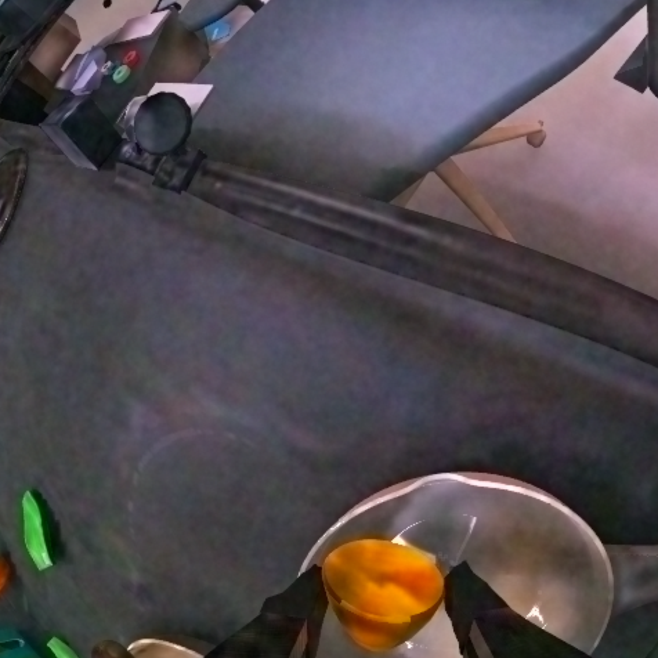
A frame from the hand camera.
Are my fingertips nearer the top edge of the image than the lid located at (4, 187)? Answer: No.
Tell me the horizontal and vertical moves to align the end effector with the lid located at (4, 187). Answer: Left 34.1 cm; up 16.2 cm.
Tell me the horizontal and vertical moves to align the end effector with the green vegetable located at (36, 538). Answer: Left 24.3 cm; down 8.9 cm.
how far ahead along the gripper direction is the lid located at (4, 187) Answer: 16.5 cm.
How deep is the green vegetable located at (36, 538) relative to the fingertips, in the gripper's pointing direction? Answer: 4.0 cm.
